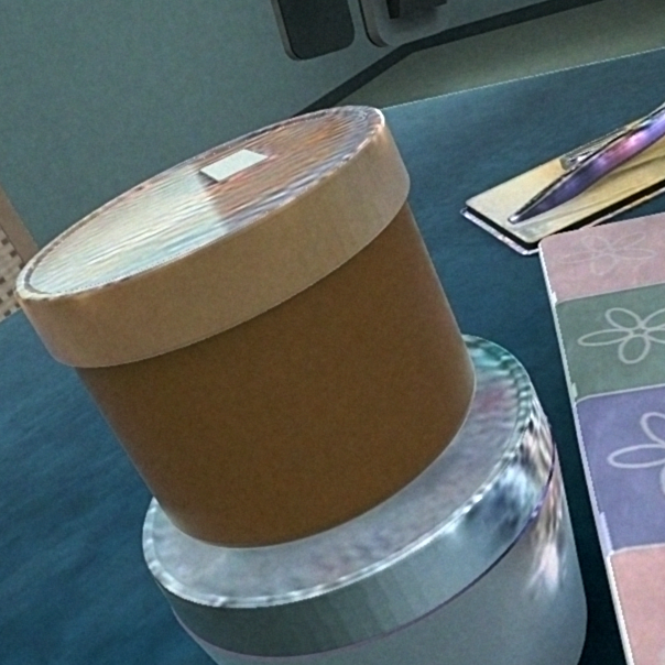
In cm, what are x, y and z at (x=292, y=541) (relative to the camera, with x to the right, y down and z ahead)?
(-0.8, 4.1, 17.0)

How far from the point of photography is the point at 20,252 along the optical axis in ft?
3.765

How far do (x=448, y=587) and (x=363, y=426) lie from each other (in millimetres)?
34

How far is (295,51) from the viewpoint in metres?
0.263

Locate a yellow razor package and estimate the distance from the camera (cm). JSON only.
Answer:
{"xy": [599, 178], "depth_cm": 42.9}

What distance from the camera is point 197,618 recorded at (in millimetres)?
174

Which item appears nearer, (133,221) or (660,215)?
(133,221)

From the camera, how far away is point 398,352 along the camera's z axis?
165mm

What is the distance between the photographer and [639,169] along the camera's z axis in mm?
427

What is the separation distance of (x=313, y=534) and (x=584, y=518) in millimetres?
106

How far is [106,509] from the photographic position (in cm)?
36.2

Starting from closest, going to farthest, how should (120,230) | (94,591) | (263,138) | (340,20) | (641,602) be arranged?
(641,602) < (120,230) < (263,138) < (340,20) < (94,591)

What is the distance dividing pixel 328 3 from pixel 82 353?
156 millimetres

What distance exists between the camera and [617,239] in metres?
0.278

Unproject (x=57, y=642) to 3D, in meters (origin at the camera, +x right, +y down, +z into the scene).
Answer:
(-0.094, 0.106, 0.295)

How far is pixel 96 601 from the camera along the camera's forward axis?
0.306 meters

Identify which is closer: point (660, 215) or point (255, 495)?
point (255, 495)
